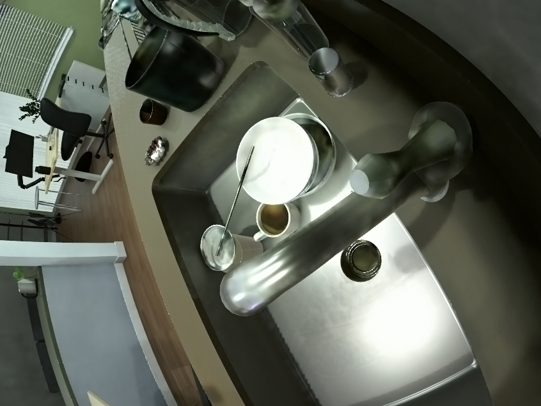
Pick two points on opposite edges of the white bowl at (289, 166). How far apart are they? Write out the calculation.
True size ≈ 16.2 cm
Edge pixels: (261, 202), (288, 119)
Apparent size = sqrt((288 - 261)^2 + (202 - 119)^2) = 87 px
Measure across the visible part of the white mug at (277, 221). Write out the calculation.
True size ≈ 9.3 cm
Edge pixels: (257, 222), (300, 221)
Apparent size = sqrt((300 - 257)^2 + (222 - 221)^2) = 43 px
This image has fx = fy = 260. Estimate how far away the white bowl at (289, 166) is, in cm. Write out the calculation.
Distance from the camera = focal length * true size / apparent size = 260 * 16.2 / 87 = 48.4 cm
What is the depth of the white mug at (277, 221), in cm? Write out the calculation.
Distance from the camera = focal length * true size / apparent size = 260 * 9.3 / 43 = 56.2 cm
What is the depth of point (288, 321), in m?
0.534
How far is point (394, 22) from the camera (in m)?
0.200
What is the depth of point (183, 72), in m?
0.431
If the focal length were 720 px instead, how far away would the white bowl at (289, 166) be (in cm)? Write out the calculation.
Distance from the camera = focal length * true size / apparent size = 720 * 16.2 / 87 = 134.1 cm
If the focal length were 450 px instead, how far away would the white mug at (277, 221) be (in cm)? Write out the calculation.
Distance from the camera = focal length * true size / apparent size = 450 * 9.3 / 43 = 97.3 cm
